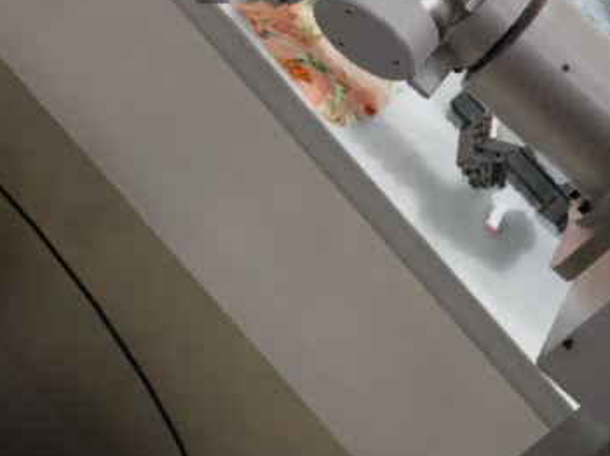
Input: depth from camera for point (225, 150)
[A] 13.9 m
[B] 4.1 m
[C] 6.1 m
[D] 9.2 m
Output: B
Input: Taking depth into account, what's the distance between point (419, 204) and point (143, 37)?
[A] 0.6 m
[B] 1.0 m
[C] 0.4 m
Output: B
Input: Which has the lower depth value, point (419, 204) or point (128, 105)?
[A] point (419, 204)
[B] point (128, 105)
Output: A
Input: What's the straight distance from point (194, 260) over to point (490, 143)?
[A] 0.8 m
[B] 1.2 m
Output: B
Input: Depth to point (143, 37), please.
[A] 4.1 m
[B] 8.2 m
[C] 2.0 m
Output: A
